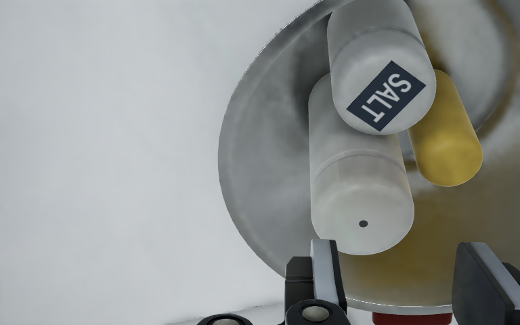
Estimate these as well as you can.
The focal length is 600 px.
(1) Exercise: find the lateral displacement from the fingertips to the spot at (405, 80). Give it in cm. Format: JSON Count left as positive.
Solution: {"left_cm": -1.2}
(2) What planar move lines the claw up with the spot at (419, 58), no forward motion (cm)? Format: JSON Count left and down as positive.
Solution: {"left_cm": -1.6, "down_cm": -5.4}
(3) In the left-right direction, how far is the spot at (80, 42) from the fingers (cm)? Format: JSON Count left as positive.
Solution: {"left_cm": 12.3}
(4) Estimate how much forward motion is left before the fingertips come level with the toy shaker at (391, 87). Give it in cm. Format: JSON
Solution: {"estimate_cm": 5.8}
(5) Report the distance the spot at (405, 80) lies ahead of the fingertips along the gripper's heading. Give it in cm. Format: JSON
Solution: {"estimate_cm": 5.7}
(6) Robot self-check: advance 8 centimeters in gripper direction; still short of the spot at (419, 58)? Format: JSON
Solution: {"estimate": false}
